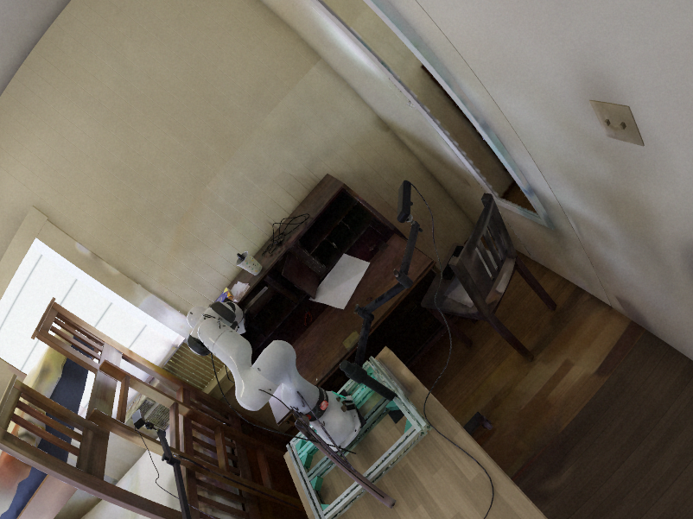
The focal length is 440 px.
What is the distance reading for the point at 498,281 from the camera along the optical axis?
1.898m

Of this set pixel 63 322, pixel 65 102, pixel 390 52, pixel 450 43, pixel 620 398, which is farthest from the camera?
pixel 63 322

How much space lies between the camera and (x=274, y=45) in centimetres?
204.0

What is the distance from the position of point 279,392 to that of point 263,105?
1.406 m

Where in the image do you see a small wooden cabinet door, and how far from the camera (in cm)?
[292,266], 214.9 cm

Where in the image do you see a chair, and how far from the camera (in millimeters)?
[470, 268], 1636 millimeters

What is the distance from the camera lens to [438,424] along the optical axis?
1267mm

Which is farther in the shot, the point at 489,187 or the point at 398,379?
the point at 489,187

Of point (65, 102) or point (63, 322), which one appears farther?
point (63, 322)

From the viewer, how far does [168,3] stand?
178.0cm

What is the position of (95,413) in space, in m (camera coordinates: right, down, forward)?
(-1.040, 0.643, 1.571)

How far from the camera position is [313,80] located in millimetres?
2177

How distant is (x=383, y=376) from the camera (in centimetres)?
150.7

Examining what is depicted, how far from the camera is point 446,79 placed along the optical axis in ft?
4.354

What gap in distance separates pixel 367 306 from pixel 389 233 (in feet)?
2.350

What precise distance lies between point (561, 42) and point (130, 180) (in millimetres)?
1980

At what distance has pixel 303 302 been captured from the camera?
2.251m

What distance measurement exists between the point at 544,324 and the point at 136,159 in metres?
2.224

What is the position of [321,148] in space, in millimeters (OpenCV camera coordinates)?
(-132, -592, 2329)

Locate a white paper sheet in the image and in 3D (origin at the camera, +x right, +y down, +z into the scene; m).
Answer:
(337, 288), at (-0.043, 0.140, 2.110)
